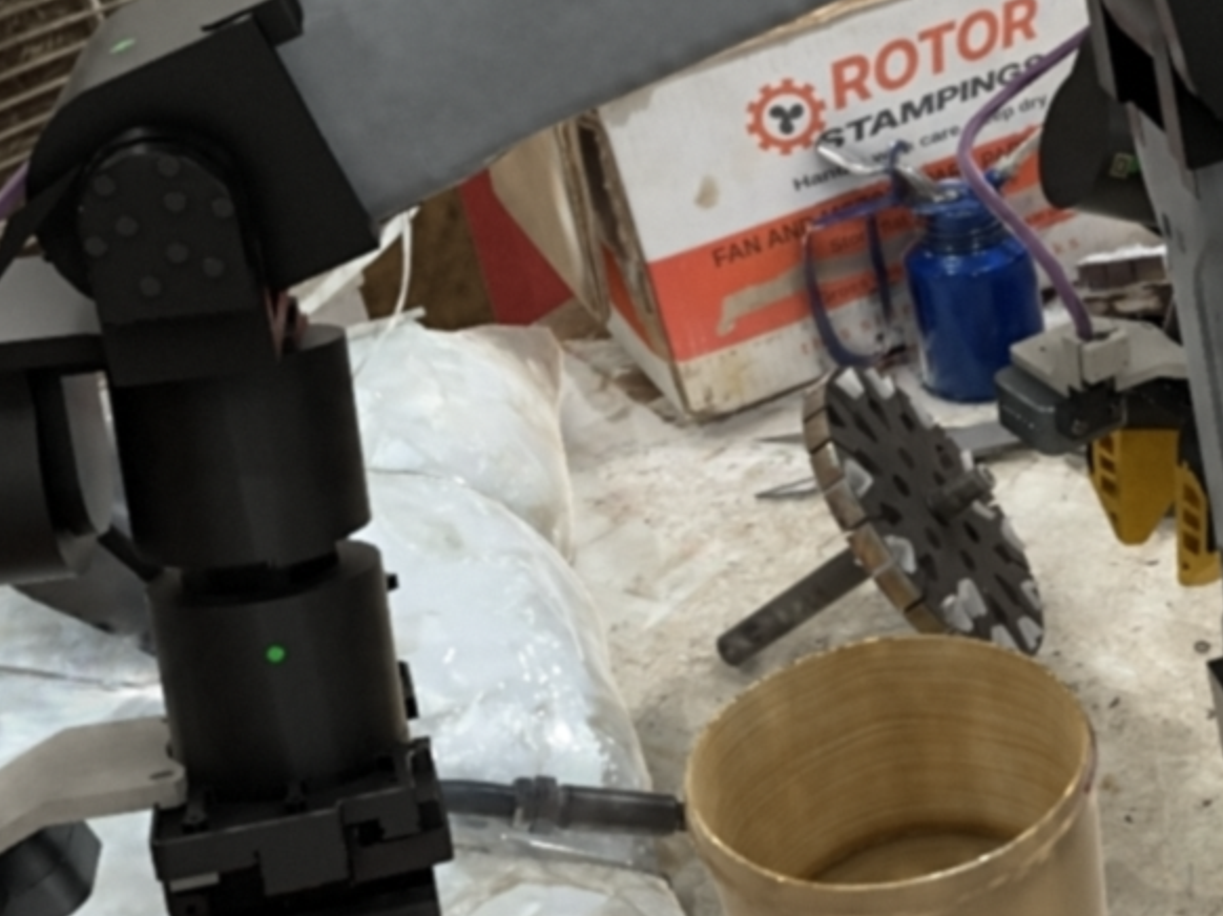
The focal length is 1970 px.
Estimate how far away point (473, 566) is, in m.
0.86
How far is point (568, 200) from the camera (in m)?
1.08
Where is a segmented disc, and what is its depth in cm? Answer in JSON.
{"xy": [860, 469], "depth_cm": 83.4}
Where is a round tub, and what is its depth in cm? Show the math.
Position in the image: (917, 887)
Endpoints: (712, 879), (1100, 856)
Span in pixels = √((1100 − 712)² + (879 − 856)²) = 389 px
Real span ≈ 13.5 cm
Distance from the camera = focal length × real span / span in pixels = 1970 × 13.5 / 389 = 68.4 cm
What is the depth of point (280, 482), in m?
0.46
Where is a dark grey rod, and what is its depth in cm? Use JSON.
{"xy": [568, 814], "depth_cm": 76.4}
